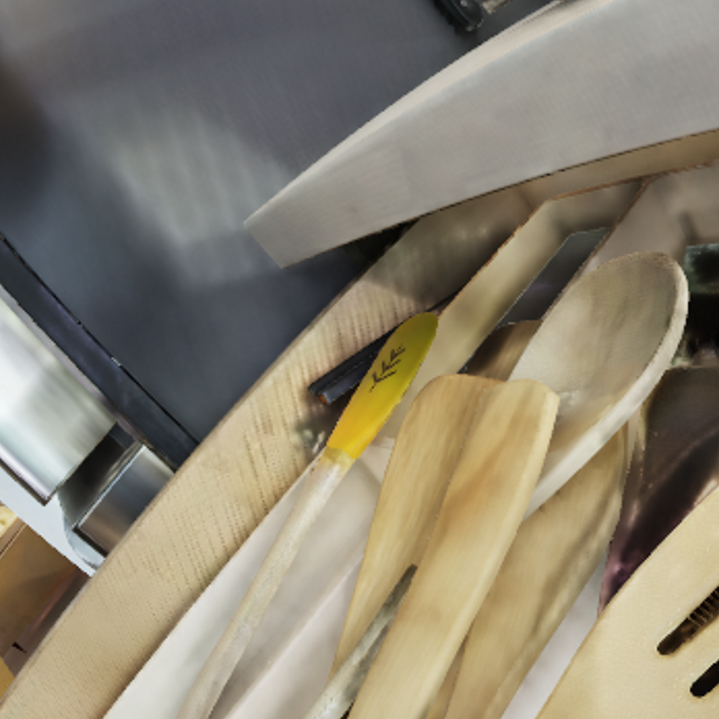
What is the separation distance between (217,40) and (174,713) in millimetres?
410

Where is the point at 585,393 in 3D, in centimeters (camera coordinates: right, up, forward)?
(6.7, -0.9, 16.8)

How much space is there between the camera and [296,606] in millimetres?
294

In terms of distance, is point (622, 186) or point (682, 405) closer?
point (682, 405)

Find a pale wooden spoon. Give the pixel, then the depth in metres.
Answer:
(633, 333), 0.166 metres

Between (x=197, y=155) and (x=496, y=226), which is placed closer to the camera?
(x=197, y=155)

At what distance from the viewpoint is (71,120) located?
12.64 inches

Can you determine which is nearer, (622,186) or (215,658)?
(215,658)

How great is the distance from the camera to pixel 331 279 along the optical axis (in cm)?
40.2

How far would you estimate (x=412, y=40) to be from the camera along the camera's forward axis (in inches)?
16.84

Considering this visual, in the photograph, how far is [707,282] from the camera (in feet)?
0.834

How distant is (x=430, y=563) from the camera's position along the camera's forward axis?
156mm

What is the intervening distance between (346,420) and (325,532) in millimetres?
64

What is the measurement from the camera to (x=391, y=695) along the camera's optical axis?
0.139 meters

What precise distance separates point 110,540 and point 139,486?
0.040 m

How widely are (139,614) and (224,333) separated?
0.577ft

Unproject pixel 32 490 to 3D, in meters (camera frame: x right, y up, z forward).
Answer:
(-0.203, -0.074, 0.322)

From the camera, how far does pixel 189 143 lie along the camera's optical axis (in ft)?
1.167
